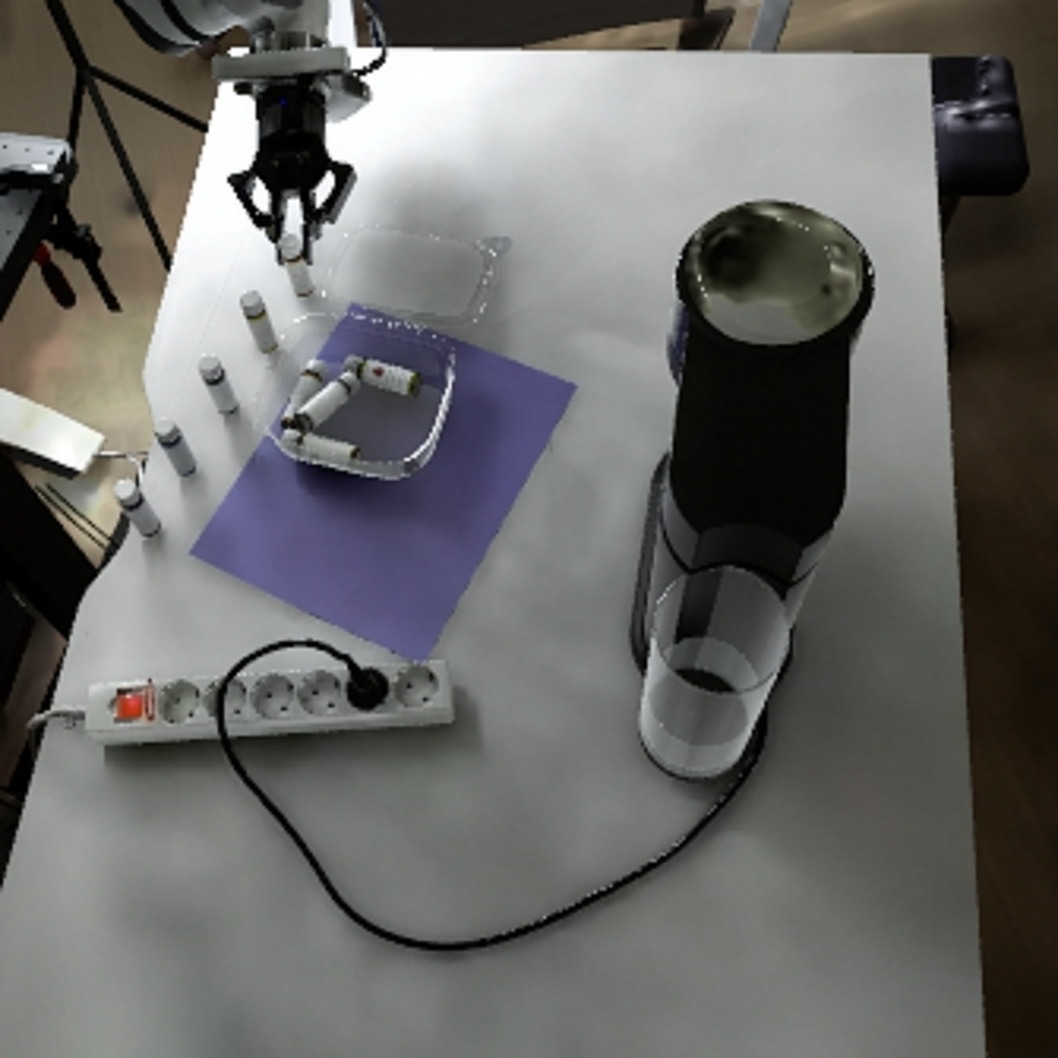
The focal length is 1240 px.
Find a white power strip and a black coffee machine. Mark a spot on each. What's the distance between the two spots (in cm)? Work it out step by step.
White power strip: at (247, 715), depth ~ 107.2 cm
Black coffee machine: at (762, 450), depth ~ 84.5 cm
Gap across the image ~ 43.6 cm
Depth gap = 107.2 - 84.5 = 22.7 cm
Distance = sqrt(gap across the image**2 + depth gap**2) = sqrt(43.6**2 + 22.7**2) = 49.2 cm
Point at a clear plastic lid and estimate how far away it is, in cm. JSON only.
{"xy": [443, 279], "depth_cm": 127.6}
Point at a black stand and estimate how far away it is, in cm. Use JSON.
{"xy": [86, 77], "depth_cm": 187.1}
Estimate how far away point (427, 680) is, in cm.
108.5
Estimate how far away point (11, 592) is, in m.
2.00
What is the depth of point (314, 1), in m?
1.28
